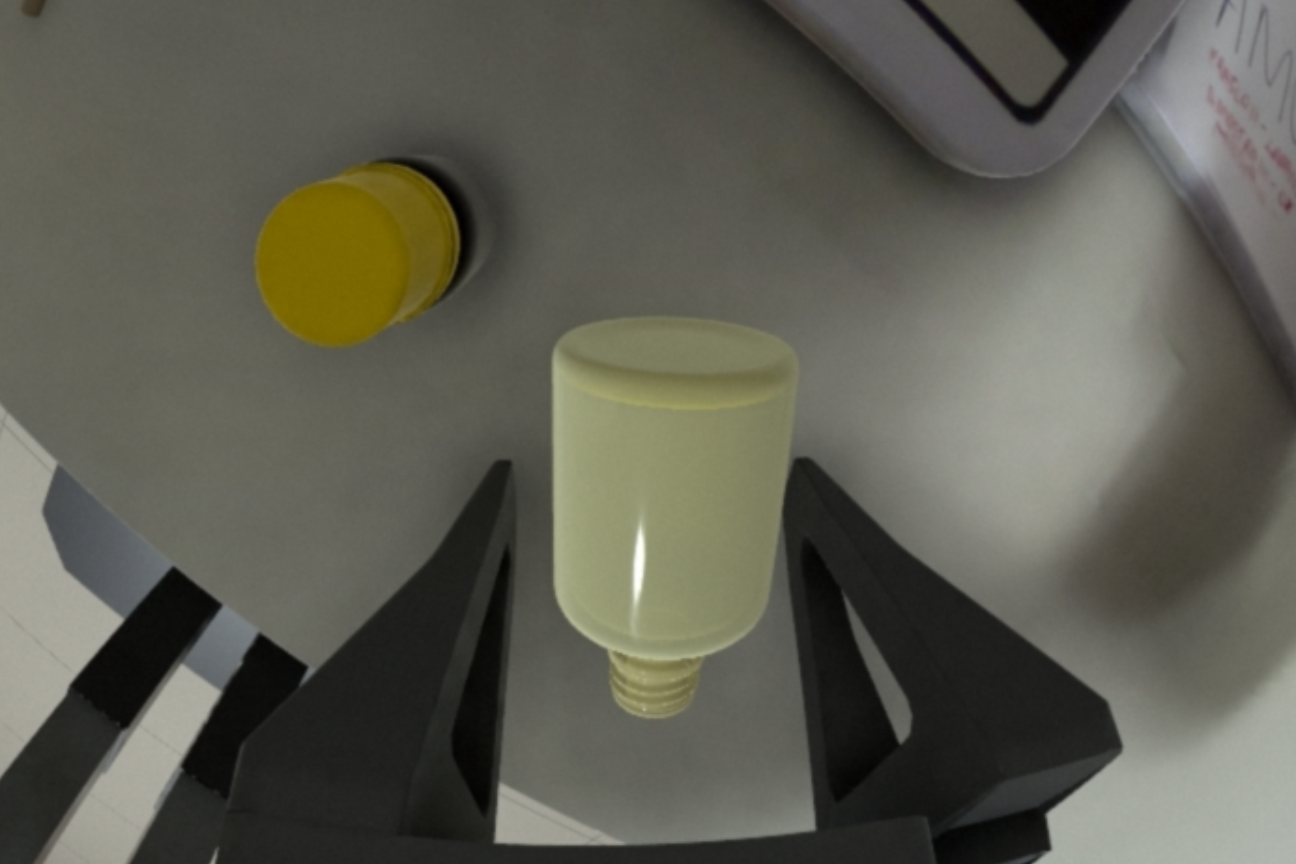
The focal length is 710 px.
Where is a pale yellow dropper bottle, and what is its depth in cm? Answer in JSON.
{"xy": [692, 548], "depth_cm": 10.3}
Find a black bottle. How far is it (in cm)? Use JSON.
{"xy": [477, 208], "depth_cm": 10.8}
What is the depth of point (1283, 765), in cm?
20.0
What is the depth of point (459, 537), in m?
0.101
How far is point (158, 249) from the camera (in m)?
0.128
